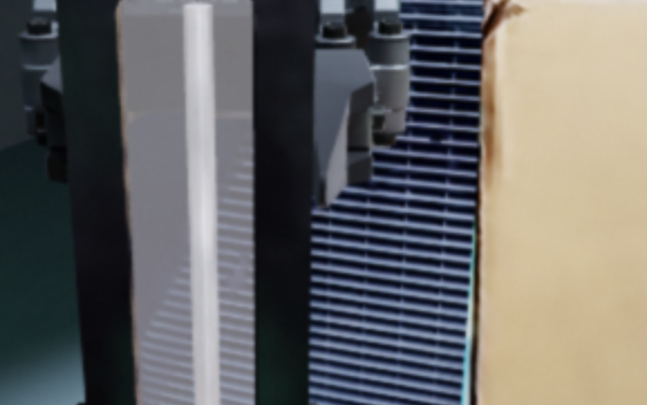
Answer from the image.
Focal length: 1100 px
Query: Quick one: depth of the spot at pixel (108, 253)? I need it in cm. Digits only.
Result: 14.4
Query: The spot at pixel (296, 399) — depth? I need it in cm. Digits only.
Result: 15.3
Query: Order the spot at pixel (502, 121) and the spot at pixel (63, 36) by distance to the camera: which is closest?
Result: spot at pixel (63, 36)
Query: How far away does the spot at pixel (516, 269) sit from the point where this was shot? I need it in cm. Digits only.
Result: 46.0
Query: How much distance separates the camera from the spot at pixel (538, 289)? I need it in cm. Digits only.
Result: 46.2
